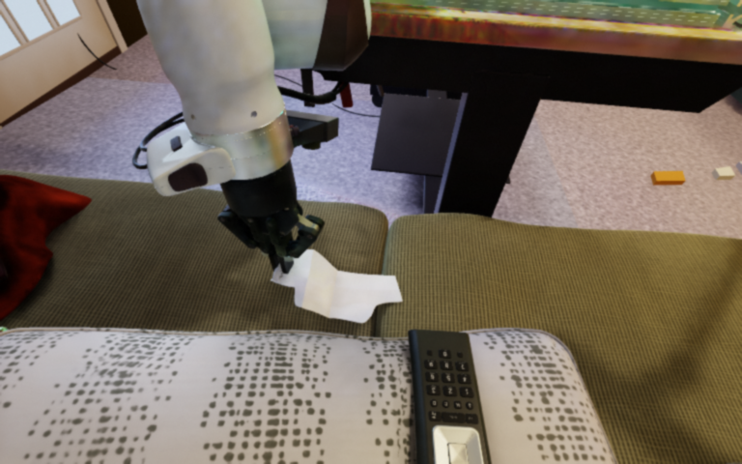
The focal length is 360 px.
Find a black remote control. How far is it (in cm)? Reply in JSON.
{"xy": [456, 441], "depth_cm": 24.9}
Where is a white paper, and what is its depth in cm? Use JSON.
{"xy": [312, 271], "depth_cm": 48.4}
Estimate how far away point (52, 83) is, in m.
1.590
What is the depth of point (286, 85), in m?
1.769
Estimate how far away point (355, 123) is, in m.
1.553
